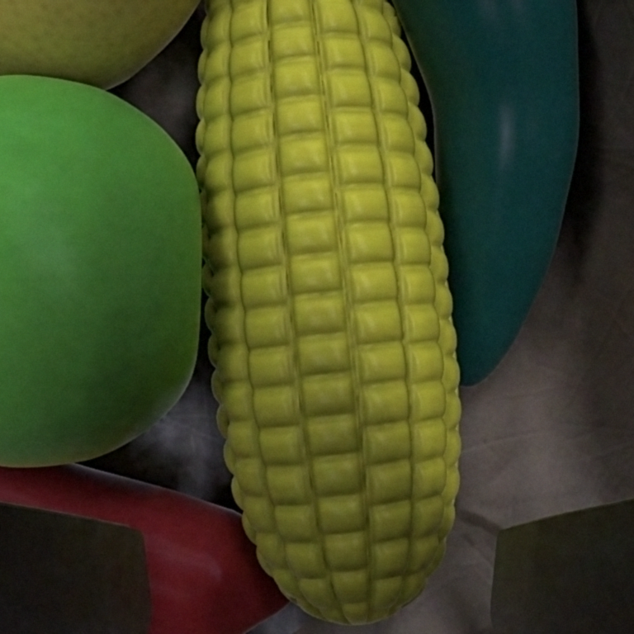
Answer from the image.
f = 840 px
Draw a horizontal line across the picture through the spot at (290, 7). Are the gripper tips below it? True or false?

true

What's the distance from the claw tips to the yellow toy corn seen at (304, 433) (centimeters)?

1.4cm

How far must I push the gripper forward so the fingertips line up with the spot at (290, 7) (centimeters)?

3.0cm

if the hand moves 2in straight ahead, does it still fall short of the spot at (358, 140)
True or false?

false

